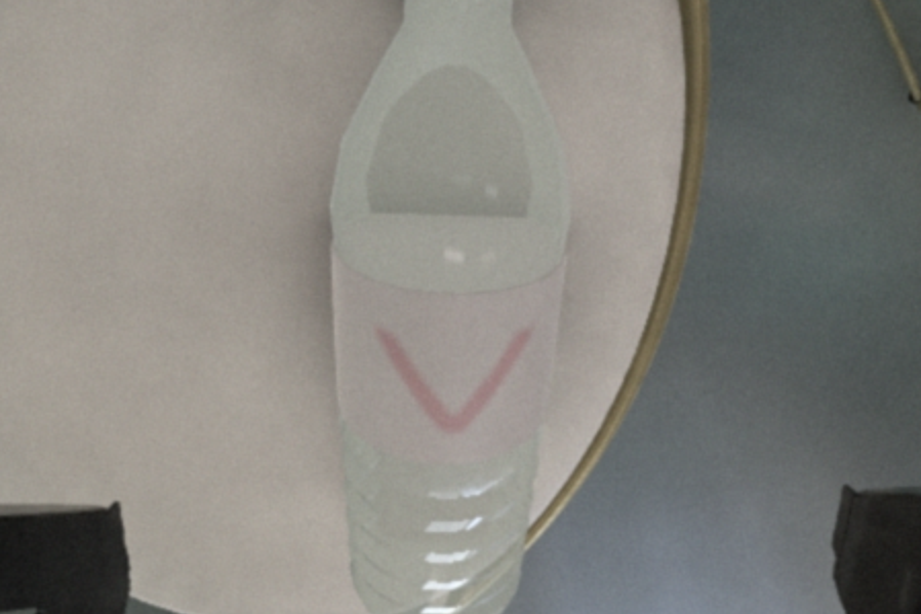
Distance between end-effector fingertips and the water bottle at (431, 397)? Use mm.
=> 94
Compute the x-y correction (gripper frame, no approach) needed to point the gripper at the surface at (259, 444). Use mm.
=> left by 75, then down by 44
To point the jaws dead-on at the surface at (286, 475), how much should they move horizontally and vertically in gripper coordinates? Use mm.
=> left by 66, then down by 58
